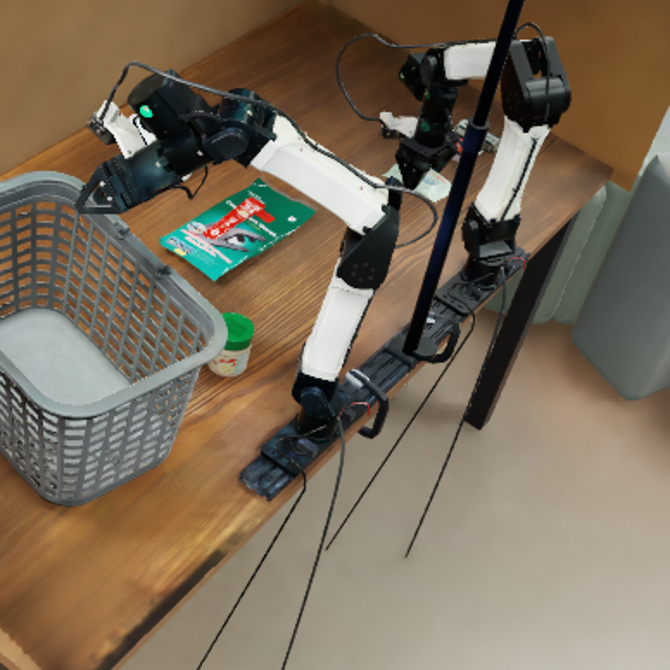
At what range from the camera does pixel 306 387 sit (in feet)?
6.32

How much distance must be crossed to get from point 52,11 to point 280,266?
0.57 meters

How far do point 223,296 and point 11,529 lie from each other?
60.2 cm

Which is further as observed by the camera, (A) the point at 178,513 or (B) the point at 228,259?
(B) the point at 228,259

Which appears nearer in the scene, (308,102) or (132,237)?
(132,237)

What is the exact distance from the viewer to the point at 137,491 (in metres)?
1.91

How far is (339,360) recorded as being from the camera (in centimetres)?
189.5

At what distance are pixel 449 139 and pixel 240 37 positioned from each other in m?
0.62

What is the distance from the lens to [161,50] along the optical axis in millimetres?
2589

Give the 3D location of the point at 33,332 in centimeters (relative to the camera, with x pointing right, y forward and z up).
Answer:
(-47.4, 206.2, 0.4)

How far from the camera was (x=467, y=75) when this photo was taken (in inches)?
88.19

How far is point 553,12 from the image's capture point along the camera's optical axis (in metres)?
2.65

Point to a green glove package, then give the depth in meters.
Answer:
(227, 256), 2.282 meters

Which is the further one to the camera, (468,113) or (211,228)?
(468,113)

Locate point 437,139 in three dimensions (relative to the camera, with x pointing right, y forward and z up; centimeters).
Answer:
(18.3, 239.3, 35.0)

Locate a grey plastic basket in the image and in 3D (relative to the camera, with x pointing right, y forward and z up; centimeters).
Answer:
[64, 373], at (-41.6, 201.3, -6.0)

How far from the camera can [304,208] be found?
7.982ft

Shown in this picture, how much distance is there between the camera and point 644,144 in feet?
8.76

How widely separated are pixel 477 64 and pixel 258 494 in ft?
2.65
